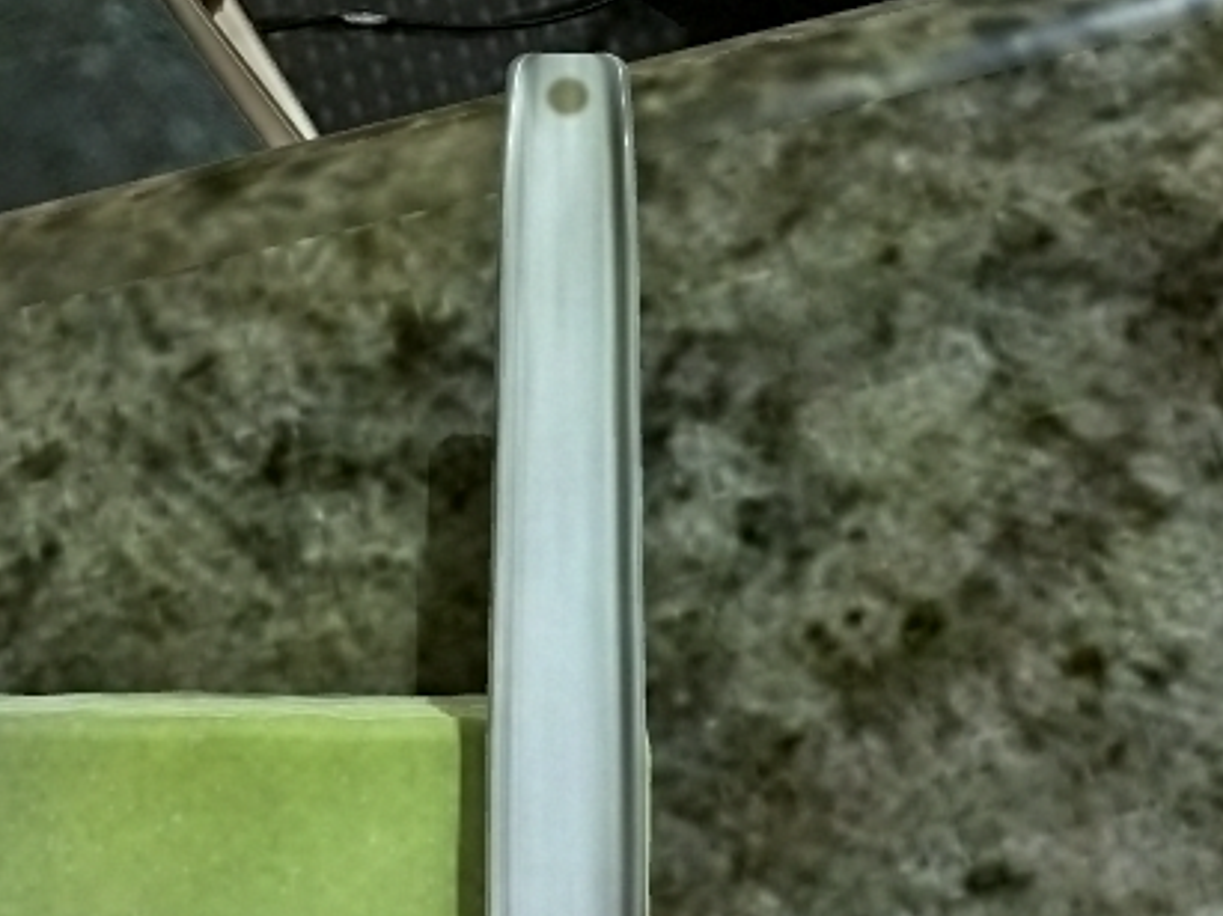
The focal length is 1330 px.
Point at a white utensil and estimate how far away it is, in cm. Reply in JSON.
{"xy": [560, 626], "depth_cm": 10.1}
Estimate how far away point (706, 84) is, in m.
0.14
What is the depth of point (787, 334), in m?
0.14
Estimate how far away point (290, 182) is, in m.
0.14
